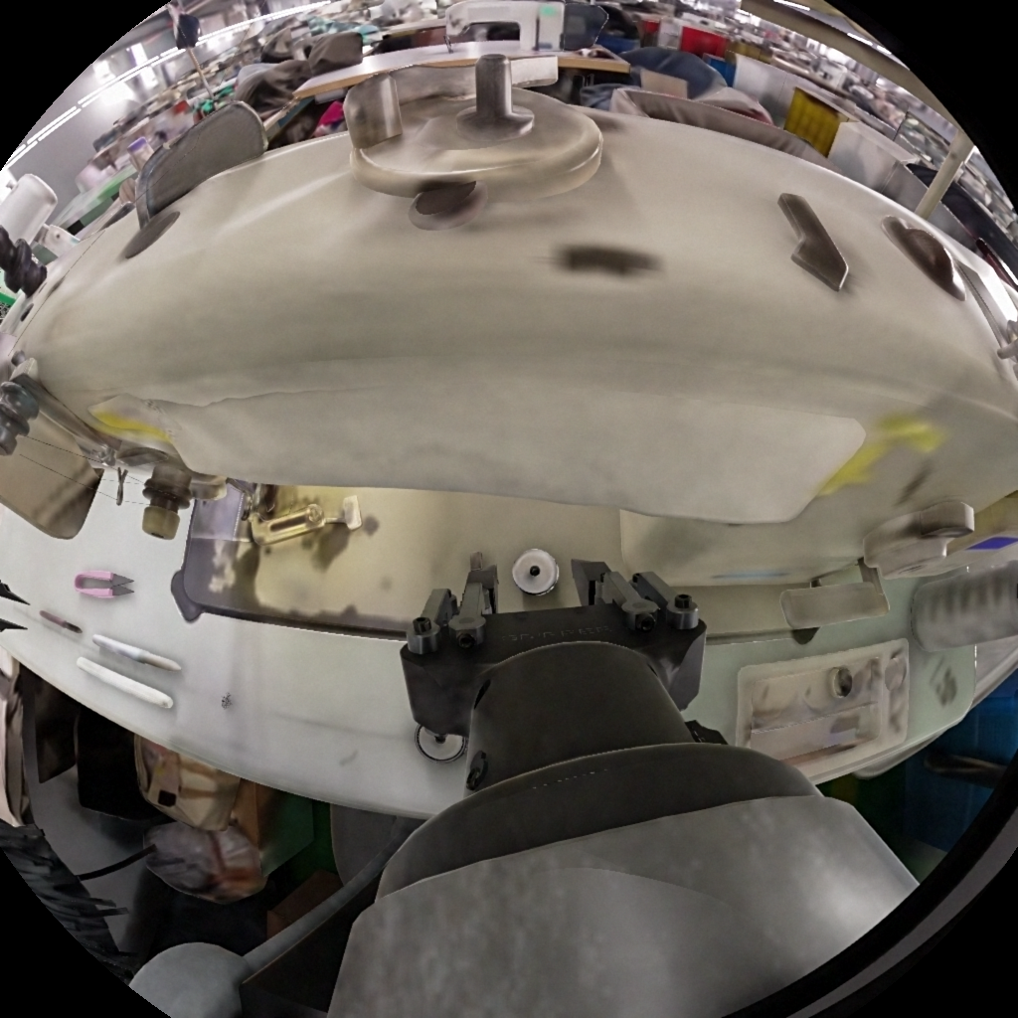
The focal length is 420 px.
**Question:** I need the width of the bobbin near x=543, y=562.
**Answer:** Just about 2.5 centimeters.

